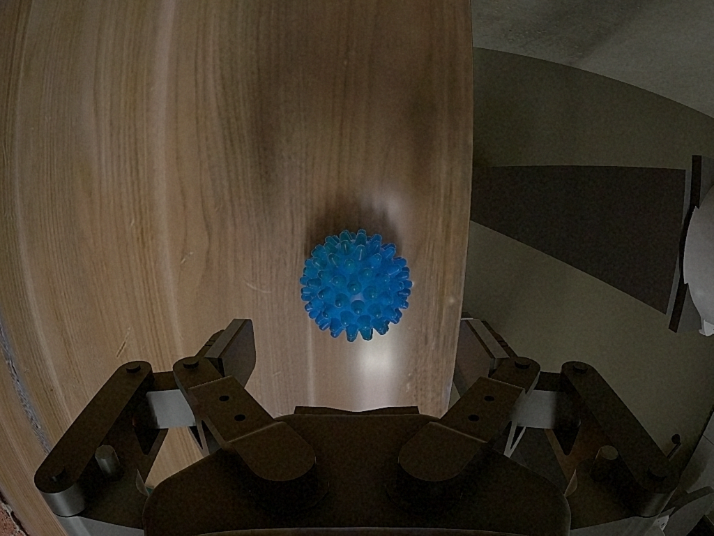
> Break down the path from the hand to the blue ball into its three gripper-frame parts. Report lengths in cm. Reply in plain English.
Getting the fingertips onto the blue ball requires moving 1.1 cm left, 0.6 cm up and 4.7 cm forward.
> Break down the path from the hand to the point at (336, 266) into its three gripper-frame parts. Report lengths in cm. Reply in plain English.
Getting the fingertips onto the point at (336, 266) requires moving 1.1 cm left, 1.7 cm up and 5.2 cm forward.
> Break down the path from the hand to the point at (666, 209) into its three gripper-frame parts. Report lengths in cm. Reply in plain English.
Getting the fingertips onto the point at (666, 209) requires moving 30.1 cm right, 5.6 cm up and 12.9 cm forward.
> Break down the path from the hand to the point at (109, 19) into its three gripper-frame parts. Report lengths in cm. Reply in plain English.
Getting the fingertips onto the point at (109, 19) requires moving 20.1 cm left, 21.1 cm up and 10.4 cm forward.
